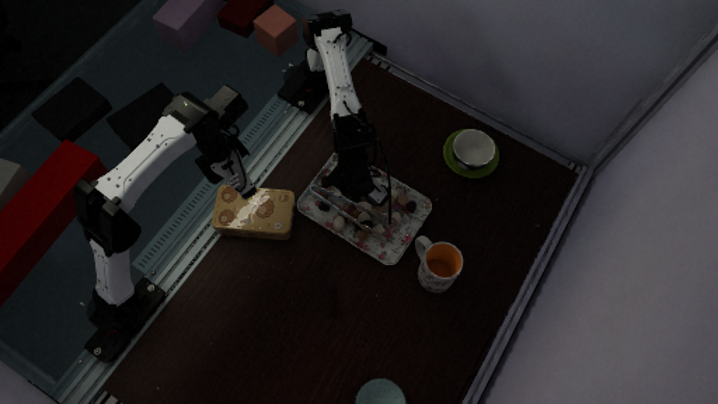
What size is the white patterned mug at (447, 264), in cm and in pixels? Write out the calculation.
Real size ≈ 10.1 cm
Edges: (420, 264), (462, 264)
Size in the image = 462 − 420 = 42 px
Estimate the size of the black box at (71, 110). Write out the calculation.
Real size ≈ 16.4 cm
Edges: (47, 131), (96, 90)
Size in the image = √((96 − 47)² + (131 − 90)²) = 64 px
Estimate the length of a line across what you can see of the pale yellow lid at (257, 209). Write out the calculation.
Real size ≈ 19.4 cm
Edges: (214, 206), (292, 213)
Size in the image = √((292 − 214)² + (213 − 206)²) = 78 px
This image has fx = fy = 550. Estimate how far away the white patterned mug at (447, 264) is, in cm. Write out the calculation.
Distance = focal length × real size / size in the image = 550 × 10.1 / 42 = 132.3 cm
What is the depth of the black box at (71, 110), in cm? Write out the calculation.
Distance = focal length × real size / size in the image = 550 × 16.4 / 64 = 140.9 cm
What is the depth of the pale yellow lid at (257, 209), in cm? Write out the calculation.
Distance = focal length × real size / size in the image = 550 × 19.4 / 78 = 136.8 cm
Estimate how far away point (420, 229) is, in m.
1.430
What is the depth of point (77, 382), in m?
1.245
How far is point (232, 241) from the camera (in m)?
1.396
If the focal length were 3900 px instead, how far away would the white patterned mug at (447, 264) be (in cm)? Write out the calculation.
Distance = focal length × real size / size in the image = 3900 × 10.1 / 42 = 937.9 cm
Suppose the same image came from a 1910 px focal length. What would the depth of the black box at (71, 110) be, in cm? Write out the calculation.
Distance = focal length × real size / size in the image = 1910 × 16.4 / 64 = 489.4 cm
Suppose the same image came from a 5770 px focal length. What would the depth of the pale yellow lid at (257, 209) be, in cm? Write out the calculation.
Distance = focal length × real size / size in the image = 5770 × 19.4 / 78 = 1435.1 cm
